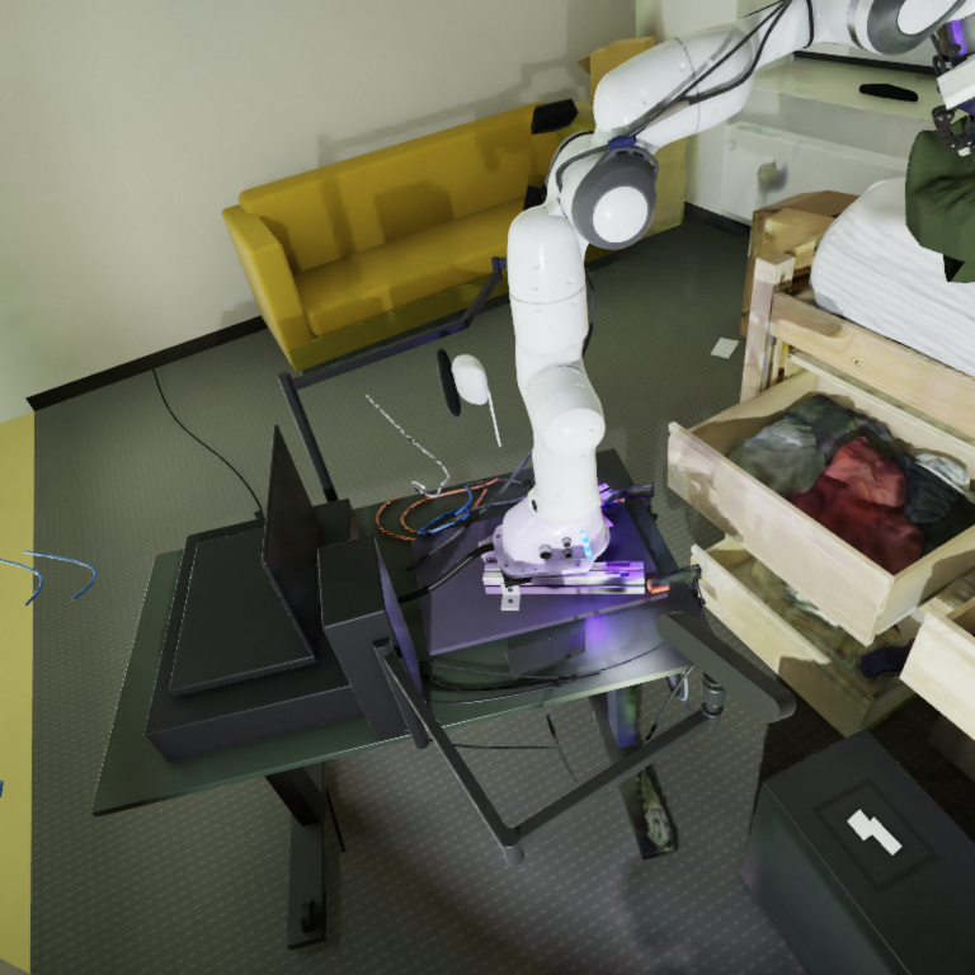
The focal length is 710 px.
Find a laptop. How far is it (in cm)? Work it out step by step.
Location: (253, 570)
Opposite edges: (241, 680), (286, 447)
Size in pixels = √((286 − 241)² + (680 − 447)²) = 237 px
Physical size ≈ 41.9 cm
Depth = focal length × physical size ÷ size in pixels = 710 × 41.9 ÷ 237 = 125.5 cm
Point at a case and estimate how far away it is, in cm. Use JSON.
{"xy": [357, 561], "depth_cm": 105.6}
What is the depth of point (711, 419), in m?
1.748
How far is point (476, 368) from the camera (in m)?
1.348
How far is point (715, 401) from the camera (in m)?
2.949
